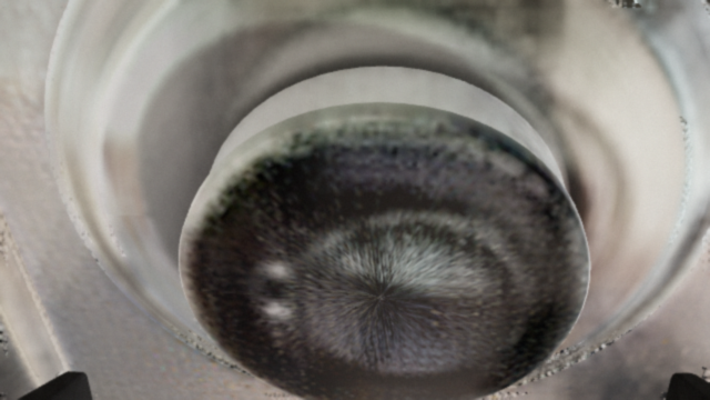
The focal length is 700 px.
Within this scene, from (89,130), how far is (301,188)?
5.1 centimetres

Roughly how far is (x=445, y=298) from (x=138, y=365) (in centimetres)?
10.3

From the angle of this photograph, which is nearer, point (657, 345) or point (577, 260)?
point (577, 260)

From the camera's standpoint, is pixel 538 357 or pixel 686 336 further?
pixel 686 336

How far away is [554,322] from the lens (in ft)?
0.425

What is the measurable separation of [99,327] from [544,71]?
12.9 cm

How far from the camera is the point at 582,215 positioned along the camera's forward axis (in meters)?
0.141

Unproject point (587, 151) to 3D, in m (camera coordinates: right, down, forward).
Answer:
(0.044, -0.009, 0.132)

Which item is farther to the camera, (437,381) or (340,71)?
(437,381)

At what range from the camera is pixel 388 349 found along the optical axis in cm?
13.5

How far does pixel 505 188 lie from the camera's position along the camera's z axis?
111 millimetres

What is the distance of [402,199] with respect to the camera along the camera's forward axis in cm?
11.3

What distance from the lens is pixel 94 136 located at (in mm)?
137

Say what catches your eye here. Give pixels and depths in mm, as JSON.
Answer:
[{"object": "burner cap", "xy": [379, 298], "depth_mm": 127}]

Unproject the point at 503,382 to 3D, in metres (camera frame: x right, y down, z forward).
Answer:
(0.030, 0.037, 0.141)

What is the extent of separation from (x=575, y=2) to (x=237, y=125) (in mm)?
62

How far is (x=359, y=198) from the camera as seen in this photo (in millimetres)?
113

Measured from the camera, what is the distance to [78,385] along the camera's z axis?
0.105 meters
